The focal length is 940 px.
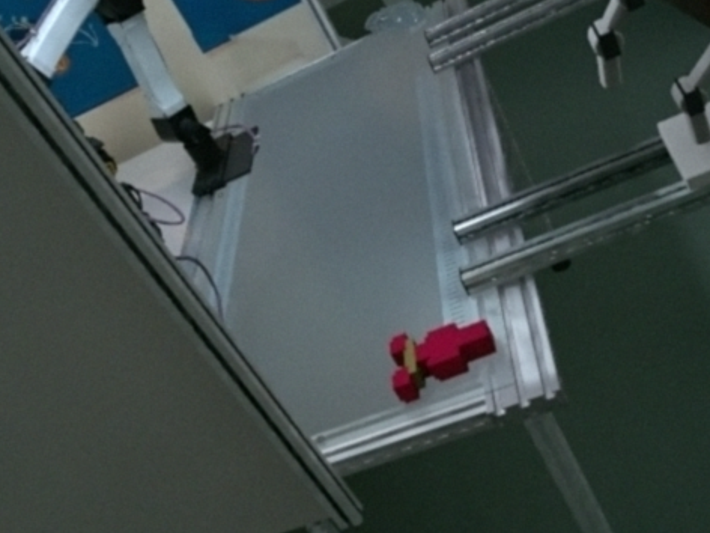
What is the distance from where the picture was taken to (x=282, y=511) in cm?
119.0

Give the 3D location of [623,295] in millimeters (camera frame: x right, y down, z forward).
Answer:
(647, 72, 2292)

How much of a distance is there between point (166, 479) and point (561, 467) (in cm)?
49.2

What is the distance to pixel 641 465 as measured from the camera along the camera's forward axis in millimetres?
1897

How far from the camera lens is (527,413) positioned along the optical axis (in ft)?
3.584

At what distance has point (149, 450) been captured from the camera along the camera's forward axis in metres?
1.124

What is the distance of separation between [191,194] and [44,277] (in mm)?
978

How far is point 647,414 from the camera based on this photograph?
1.988 m

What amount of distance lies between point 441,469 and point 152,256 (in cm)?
136.0

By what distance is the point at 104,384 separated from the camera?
105.9cm

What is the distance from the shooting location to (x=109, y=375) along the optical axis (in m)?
1.051

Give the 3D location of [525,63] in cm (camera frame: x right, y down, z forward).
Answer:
(60.1, -71.0, 340.0)

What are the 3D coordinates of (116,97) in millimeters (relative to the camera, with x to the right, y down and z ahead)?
(-556, -392, 2219)

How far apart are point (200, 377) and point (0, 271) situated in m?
0.241

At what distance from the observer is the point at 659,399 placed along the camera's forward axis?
78.90 inches

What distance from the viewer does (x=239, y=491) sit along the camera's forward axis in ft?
3.831
